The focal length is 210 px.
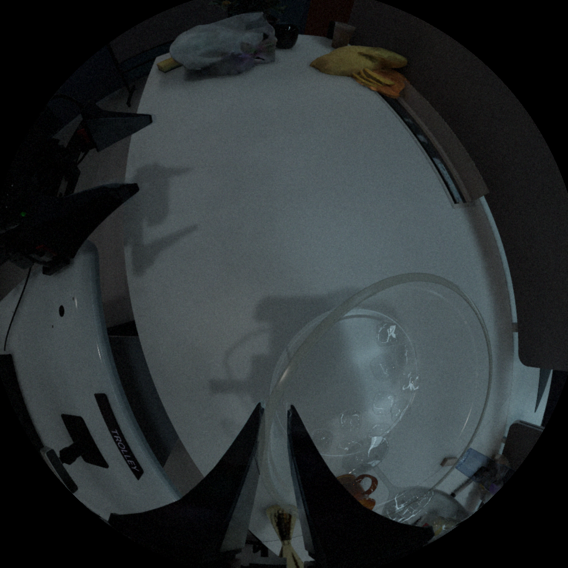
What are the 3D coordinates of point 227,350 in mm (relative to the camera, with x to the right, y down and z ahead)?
(-62, 73, 214)

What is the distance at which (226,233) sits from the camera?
230 mm

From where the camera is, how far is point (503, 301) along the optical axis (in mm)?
267

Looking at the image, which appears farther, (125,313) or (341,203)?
(125,313)

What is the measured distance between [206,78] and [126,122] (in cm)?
35.3

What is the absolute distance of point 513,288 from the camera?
9.92 inches

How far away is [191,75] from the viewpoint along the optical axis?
0.899 ft

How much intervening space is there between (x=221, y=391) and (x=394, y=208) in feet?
1.100

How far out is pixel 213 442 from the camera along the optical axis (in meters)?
0.195

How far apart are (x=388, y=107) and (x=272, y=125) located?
29.9 centimetres

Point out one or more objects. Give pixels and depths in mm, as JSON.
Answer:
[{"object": "plastic bag", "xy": [234, 61], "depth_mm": 239}]

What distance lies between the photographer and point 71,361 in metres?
0.182

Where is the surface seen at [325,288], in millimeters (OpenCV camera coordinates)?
(48, 5, 232)

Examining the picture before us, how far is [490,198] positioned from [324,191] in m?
0.410

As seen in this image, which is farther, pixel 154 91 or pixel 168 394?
pixel 154 91

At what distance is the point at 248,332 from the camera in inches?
8.60

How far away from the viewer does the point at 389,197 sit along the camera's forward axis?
10.22 inches

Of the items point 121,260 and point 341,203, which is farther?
point 121,260
